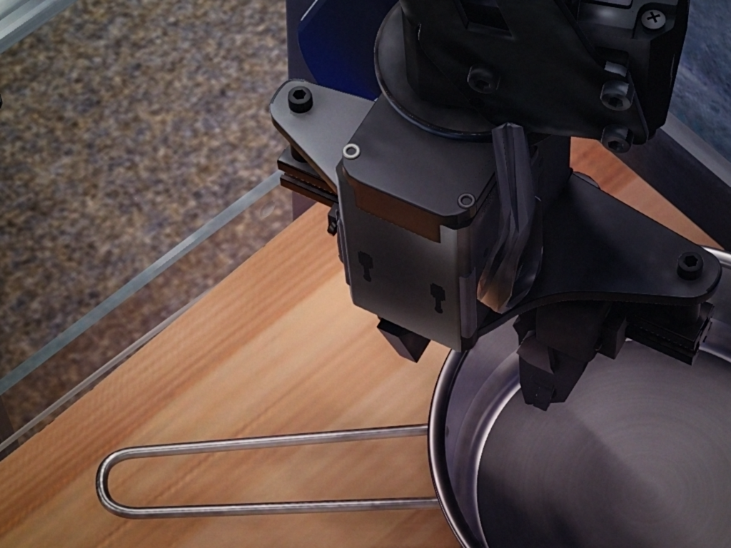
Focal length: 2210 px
> Less than 74 cm from the camera: is that where the surface at x=466, y=305 is?
yes
> closest to cam between the surface at x=107, y=257 and the surface at x=366, y=328? Tell me briefly.
The surface at x=366, y=328 sits closer.
> Is the surface at x=18, y=294 set back farther from the camera than the surface at x=540, y=81?
yes
> What distance separates the surface at x=196, y=222 from the camera in cm? A rough figure will do. Tell me briefly.
About 117 cm from the camera.
